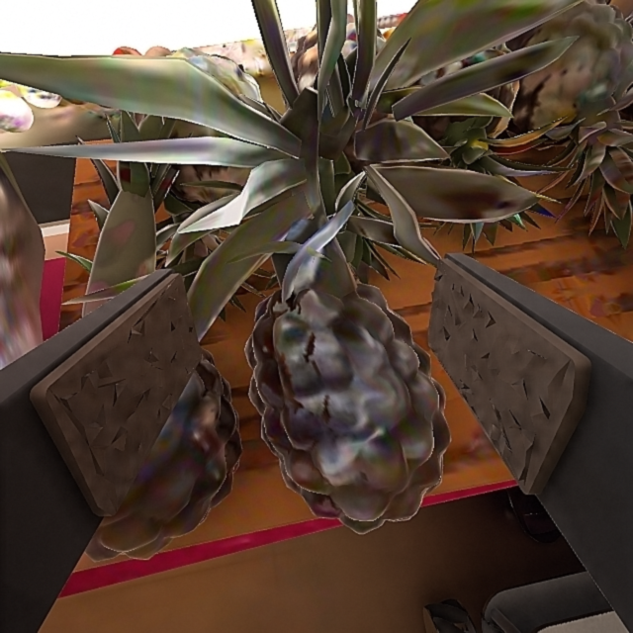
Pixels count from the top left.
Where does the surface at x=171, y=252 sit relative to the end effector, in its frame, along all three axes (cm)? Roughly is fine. 5cm left, 1cm up, 3cm forward
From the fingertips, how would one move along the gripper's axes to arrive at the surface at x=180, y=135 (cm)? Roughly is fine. 7cm left, 5cm up, 12cm forward
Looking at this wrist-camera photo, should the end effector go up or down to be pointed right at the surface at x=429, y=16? up
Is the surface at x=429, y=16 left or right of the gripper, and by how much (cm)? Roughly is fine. 4cm right
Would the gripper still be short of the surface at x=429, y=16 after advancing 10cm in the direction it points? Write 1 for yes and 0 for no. 0
